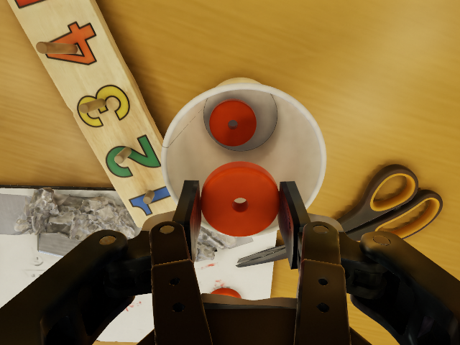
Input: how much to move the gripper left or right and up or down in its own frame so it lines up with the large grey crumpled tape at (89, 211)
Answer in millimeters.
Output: left 129 mm and down 74 mm
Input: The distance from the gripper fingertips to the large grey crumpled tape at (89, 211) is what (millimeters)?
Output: 184 mm
